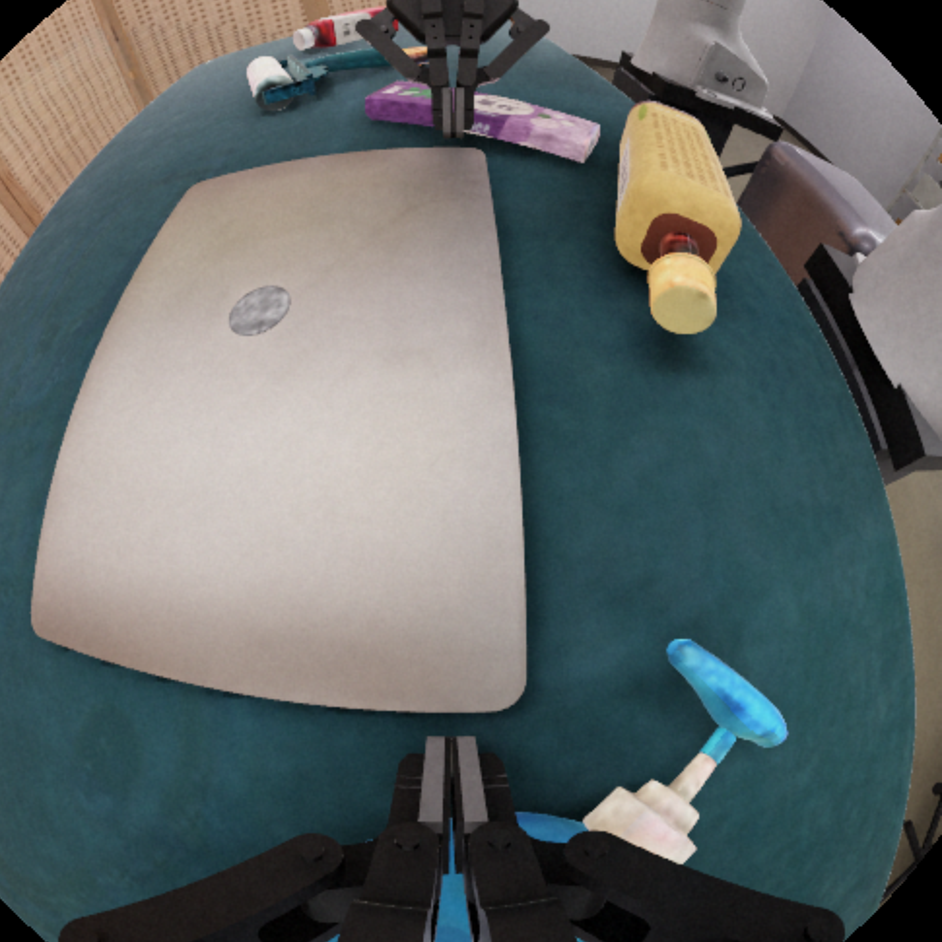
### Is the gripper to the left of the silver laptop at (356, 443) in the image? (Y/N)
N.

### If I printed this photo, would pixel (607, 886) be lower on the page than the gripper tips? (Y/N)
Y.

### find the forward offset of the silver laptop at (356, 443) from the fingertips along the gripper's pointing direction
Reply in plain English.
The gripper's remaining advance to be level with the silver laptop at (356, 443) is 4.3 cm.

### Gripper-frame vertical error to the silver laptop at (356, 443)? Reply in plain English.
The TCP, moving up or down in the tool frame to center on the silver laptop at (356, 443), needs to go 9.4 cm up.

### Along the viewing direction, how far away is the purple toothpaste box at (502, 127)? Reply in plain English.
The range from the camera to the purple toothpaste box at (502, 127) is 22.5 cm.

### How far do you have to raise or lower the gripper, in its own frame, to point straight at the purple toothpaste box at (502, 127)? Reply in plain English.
Viewed through the wrist-mounted camera, the purple toothpaste box at (502, 127) is displaced vertically from the gripper's boresight by 33.3 cm up.

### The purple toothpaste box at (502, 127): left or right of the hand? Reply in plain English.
Relative to the gripper, the purple toothpaste box at (502, 127) is on the right.

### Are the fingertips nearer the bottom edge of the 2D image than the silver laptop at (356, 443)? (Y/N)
Y.

